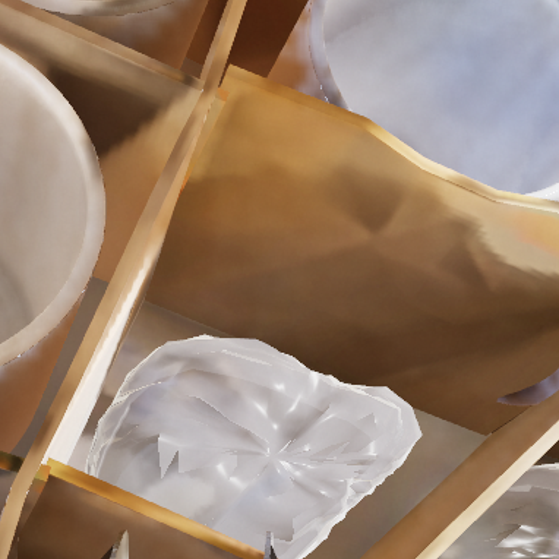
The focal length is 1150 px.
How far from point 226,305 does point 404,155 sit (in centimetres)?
9.3

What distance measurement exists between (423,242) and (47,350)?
0.095 metres

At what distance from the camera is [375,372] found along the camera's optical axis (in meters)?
0.340

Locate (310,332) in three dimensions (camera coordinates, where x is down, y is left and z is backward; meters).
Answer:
(0.015, -0.009, -0.329)

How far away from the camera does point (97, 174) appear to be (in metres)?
0.241

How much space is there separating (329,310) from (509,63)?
9.0cm

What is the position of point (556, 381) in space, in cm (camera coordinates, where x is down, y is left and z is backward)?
(2.8, -7.5, -30.9)

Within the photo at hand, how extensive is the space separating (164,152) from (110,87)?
0.92 inches

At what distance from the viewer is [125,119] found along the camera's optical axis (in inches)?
10.45

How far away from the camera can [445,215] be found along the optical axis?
26.8 cm

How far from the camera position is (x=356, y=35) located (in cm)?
33.8

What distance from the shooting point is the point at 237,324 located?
337mm

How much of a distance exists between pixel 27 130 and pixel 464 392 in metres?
0.150

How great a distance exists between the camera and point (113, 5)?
26.1 cm

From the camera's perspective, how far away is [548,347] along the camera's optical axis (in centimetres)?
30.3

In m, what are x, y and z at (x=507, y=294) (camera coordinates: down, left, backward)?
(0.004, -0.058, -0.290)

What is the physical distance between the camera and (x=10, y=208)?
0.962 feet
